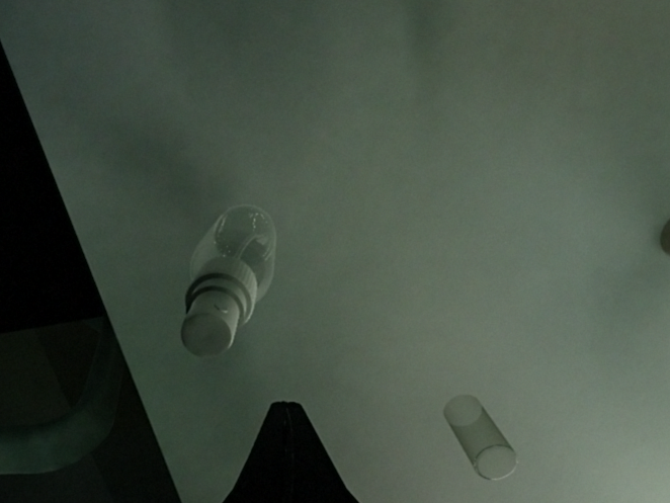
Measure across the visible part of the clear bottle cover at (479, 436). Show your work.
Physical size: about 2.3 cm
Edge pixels: (462, 448), (496, 425)
Size in pixels = sqrt((496 - 462)^2 + (448 - 425)^2) = 41 px
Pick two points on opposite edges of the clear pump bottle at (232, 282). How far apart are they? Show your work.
Physical size: about 2.9 cm
Edge pixels: (190, 275), (268, 288)
Size in pixels = sqrt((268 - 190)^2 + (288 - 275)^2) = 79 px
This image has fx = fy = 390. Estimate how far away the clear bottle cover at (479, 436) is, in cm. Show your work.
Depth = focal length * physical size / size in pixels = 390 * 2.3 / 41 = 21.9 cm
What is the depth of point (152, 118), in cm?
19.2
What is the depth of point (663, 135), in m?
0.195
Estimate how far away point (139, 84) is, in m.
0.188
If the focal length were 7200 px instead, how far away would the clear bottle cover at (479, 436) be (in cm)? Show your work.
Depth = focal length * physical size / size in pixels = 7200 * 2.3 / 41 = 403.9 cm
